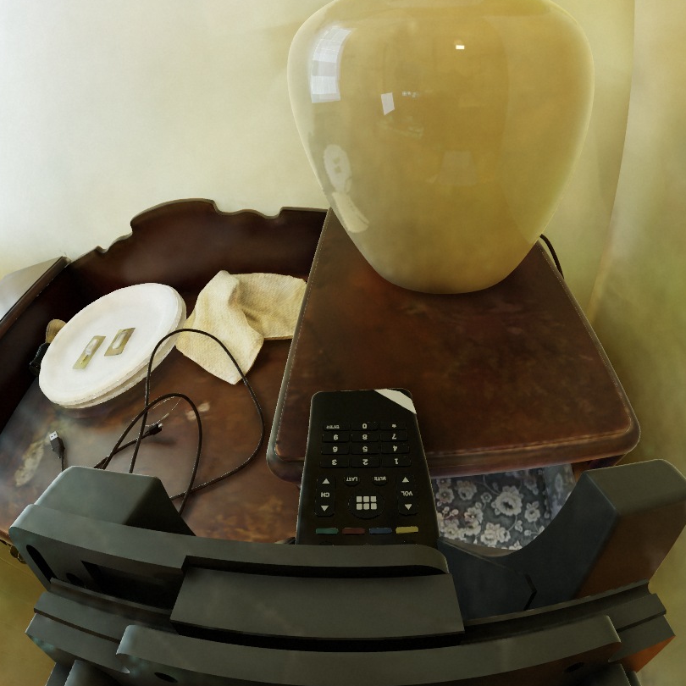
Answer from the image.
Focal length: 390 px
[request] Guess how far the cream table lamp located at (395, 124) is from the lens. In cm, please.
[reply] 18.3
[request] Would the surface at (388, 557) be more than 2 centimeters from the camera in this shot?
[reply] Yep
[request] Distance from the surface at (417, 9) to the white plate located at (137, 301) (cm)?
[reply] 59.0
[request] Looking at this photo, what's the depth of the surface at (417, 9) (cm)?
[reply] 14.2
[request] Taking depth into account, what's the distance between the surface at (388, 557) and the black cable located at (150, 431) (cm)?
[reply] 41.9
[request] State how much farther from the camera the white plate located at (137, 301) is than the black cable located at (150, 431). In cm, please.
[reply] 19.9
